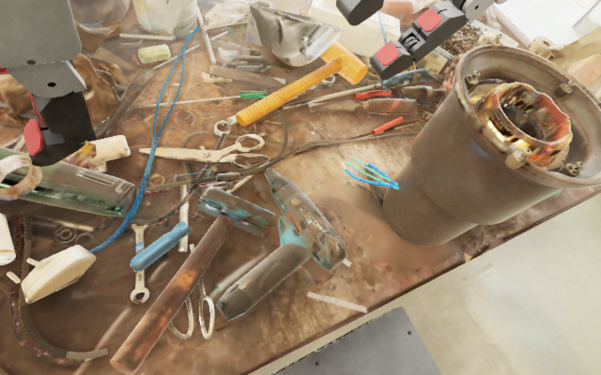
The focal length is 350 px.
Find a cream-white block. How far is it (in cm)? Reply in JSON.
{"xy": [44, 280], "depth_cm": 38.9}
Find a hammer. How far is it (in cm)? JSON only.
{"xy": [162, 316], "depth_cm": 36.9}
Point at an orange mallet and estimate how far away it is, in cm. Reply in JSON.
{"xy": [350, 69], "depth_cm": 69.3}
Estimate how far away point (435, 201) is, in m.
0.442
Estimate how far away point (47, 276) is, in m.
0.390
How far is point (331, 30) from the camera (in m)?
0.542
